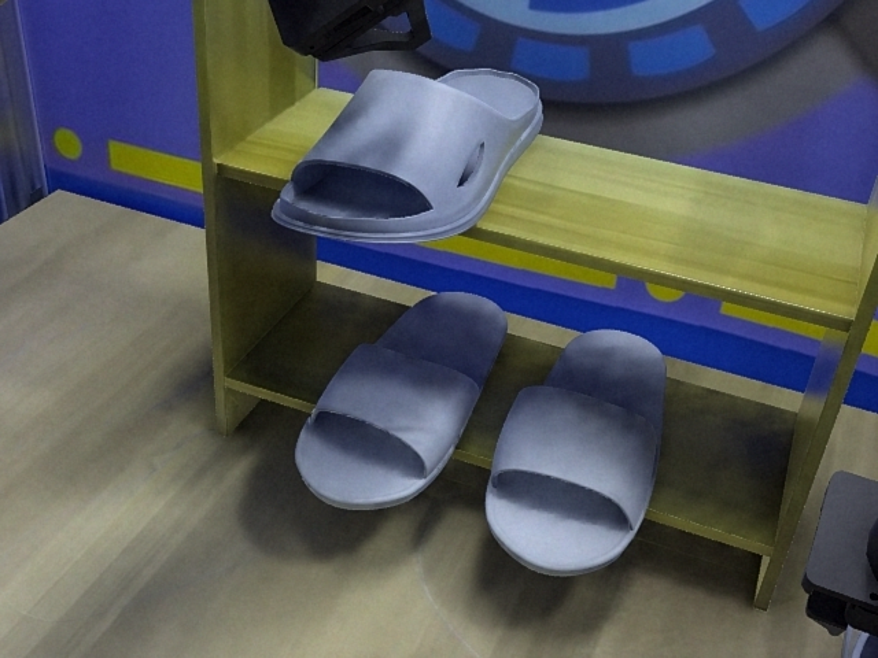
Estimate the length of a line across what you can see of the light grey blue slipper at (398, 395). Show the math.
Physical size: about 10.0 cm
Opposite edges: (344, 363), (462, 433)
Apparent size = sqrt((462 - 344)^2 + (433 - 363)^2) = 137 px
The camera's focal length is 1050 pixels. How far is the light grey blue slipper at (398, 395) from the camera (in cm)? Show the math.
Distance from the camera = focal length * physical size / apparent size = 1050 * 10.0 / 137 = 76.6 cm
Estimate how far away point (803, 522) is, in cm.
77.6
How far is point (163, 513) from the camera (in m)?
0.744
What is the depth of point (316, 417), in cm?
73.6
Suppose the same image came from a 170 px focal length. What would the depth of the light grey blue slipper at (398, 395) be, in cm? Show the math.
Distance from the camera = focal length * physical size / apparent size = 170 * 10.0 / 137 = 12.4 cm
